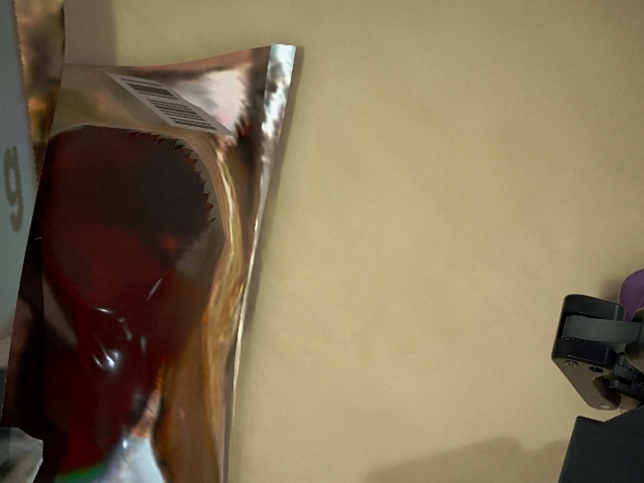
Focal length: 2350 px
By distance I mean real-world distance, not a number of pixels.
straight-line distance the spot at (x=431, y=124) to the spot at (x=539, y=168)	5.4 centimetres
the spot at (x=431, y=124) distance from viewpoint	107.6 centimetres
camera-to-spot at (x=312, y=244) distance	104.7 centimetres
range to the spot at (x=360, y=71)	108.9 centimetres
